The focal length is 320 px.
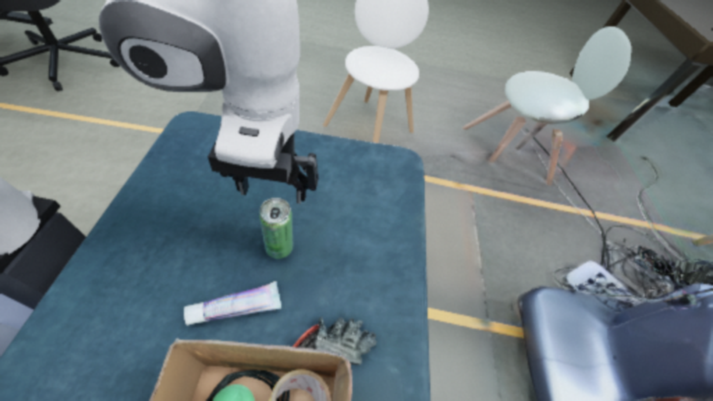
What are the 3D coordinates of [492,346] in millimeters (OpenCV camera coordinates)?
(587, 629, 1374)

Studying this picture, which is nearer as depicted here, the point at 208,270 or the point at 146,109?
the point at 208,270

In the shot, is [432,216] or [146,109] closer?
[432,216]

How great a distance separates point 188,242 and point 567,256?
183.2cm

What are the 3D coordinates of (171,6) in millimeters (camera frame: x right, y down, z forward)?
(-157, -166, 271)

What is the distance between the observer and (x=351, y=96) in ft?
7.550

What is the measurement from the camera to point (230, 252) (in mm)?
668

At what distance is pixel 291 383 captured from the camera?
51.1cm

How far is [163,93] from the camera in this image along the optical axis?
2.041 metres

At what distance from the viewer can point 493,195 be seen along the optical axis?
1.908 m

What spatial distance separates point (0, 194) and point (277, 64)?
631 millimetres

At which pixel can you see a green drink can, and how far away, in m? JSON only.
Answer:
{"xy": [275, 231], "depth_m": 0.580}

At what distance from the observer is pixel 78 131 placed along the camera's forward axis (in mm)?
1762

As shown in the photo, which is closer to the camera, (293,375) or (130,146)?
(293,375)

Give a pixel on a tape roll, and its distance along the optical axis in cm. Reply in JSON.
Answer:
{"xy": [316, 384], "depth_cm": 50.5}

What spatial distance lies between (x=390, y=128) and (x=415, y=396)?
5.896 feet

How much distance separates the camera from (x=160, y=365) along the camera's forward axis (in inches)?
20.95

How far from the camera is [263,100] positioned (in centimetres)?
34.1

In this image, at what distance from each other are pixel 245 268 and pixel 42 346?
334 mm
